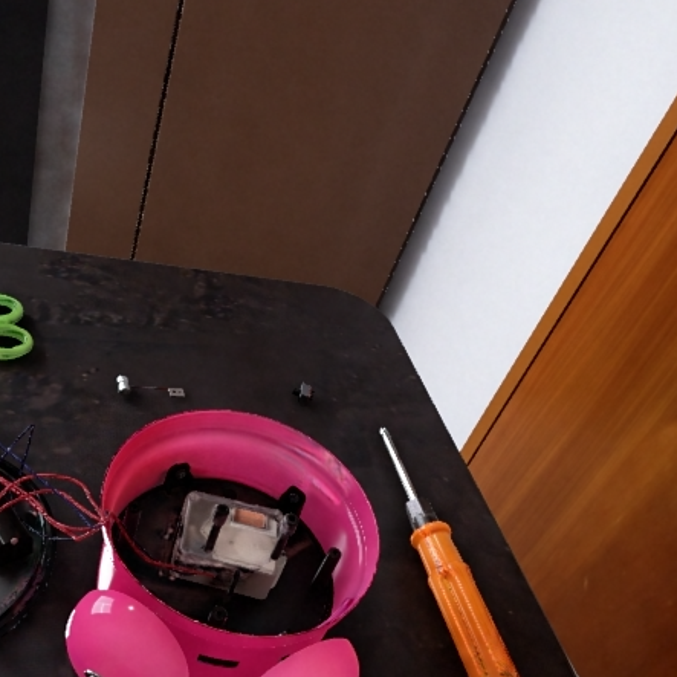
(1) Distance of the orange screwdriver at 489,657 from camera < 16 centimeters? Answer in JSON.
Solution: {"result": false}
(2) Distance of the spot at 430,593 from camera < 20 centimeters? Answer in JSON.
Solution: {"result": false}
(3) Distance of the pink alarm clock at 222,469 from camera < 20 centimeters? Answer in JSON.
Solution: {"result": false}
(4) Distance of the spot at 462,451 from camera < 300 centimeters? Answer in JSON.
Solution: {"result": true}
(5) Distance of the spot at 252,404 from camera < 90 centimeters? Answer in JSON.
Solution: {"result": true}
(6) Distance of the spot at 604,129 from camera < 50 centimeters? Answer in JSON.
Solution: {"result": false}
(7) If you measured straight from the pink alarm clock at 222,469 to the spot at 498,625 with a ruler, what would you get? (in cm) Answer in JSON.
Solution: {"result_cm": 15.9}
